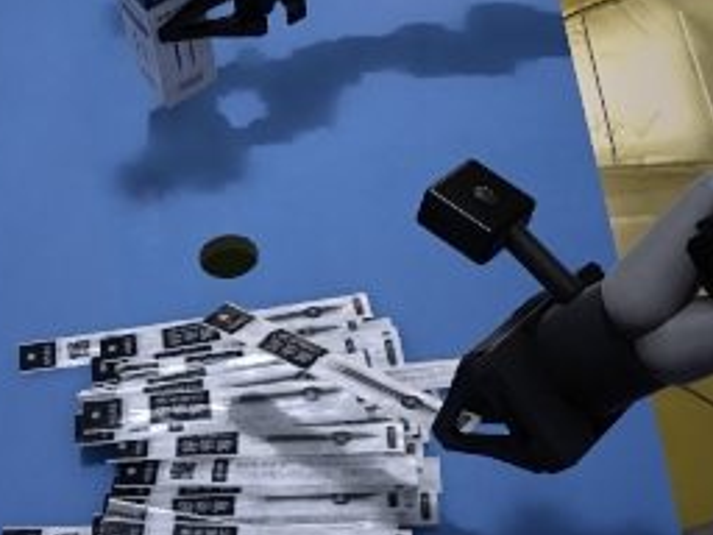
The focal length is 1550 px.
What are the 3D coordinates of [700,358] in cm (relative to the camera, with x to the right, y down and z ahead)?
(15.1, 4.0, 68.9)

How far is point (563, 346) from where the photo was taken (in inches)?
28.19

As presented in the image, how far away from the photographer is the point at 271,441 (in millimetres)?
931

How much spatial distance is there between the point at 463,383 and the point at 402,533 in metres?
0.166

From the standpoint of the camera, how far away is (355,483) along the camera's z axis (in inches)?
35.83

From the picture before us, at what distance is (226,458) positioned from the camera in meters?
0.929

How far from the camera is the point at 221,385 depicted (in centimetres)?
96.0

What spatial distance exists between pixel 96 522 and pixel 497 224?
0.331 meters

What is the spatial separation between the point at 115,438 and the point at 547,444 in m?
0.321

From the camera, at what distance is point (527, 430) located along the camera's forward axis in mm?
739

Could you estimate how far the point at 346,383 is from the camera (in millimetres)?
845

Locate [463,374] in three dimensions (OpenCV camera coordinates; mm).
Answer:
(51, 51, 750)

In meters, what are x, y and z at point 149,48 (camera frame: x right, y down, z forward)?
(-0.144, -0.151, 1.061)

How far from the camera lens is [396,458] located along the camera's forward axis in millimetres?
926

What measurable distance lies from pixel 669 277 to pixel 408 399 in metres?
0.195

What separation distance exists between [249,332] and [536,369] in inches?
8.43

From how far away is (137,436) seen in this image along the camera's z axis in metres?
0.935
